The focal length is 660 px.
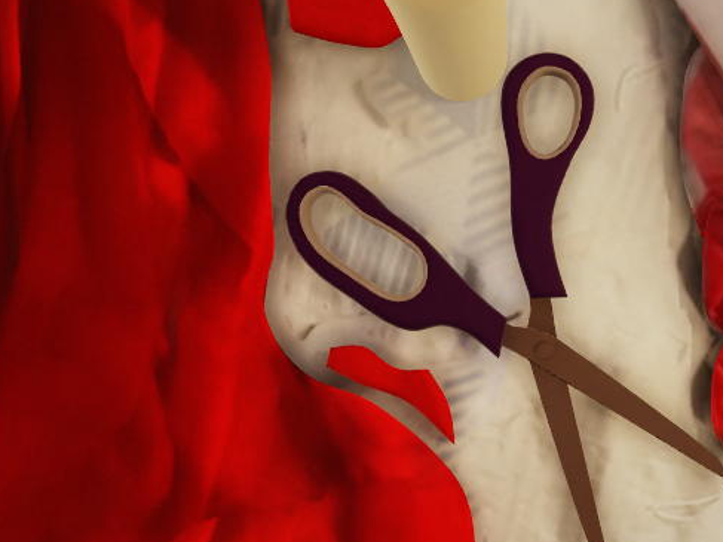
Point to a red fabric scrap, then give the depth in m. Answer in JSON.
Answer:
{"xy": [419, 397], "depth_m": 0.252}

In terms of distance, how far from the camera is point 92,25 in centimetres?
27.6

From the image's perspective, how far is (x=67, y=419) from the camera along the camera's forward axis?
28.2cm

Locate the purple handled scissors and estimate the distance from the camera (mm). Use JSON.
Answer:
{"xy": [544, 278], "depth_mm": 238}

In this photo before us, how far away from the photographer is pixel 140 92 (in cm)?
26.8

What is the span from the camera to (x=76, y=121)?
27.5 cm

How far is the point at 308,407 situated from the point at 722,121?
0.191m

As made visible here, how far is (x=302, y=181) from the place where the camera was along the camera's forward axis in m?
0.257

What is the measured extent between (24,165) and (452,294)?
169mm

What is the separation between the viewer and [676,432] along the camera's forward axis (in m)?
0.228

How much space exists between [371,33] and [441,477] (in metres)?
0.173

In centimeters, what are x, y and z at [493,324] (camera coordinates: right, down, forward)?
(5.3, 2.0, 23.9)

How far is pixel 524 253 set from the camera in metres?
0.239

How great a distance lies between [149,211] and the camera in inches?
10.39

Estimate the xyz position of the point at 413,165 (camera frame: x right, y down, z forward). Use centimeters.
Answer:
(2.5, -4.1, 25.9)
